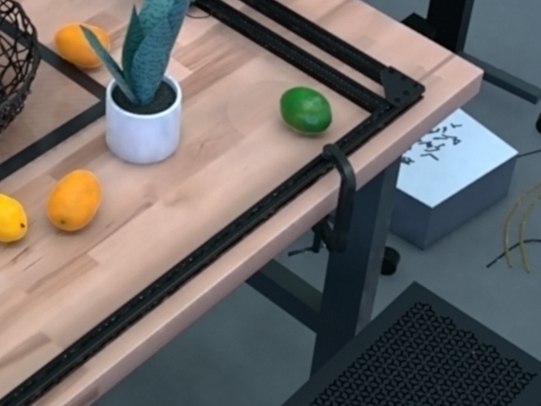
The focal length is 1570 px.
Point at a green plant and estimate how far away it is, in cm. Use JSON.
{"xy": [143, 84], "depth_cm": 190.5}
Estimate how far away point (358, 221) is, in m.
2.265
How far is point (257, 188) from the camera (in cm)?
194.0
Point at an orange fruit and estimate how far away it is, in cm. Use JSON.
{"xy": [75, 187], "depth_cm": 185.0}
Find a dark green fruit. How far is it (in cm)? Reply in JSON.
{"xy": [316, 114], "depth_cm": 198.4}
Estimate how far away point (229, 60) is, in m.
2.119
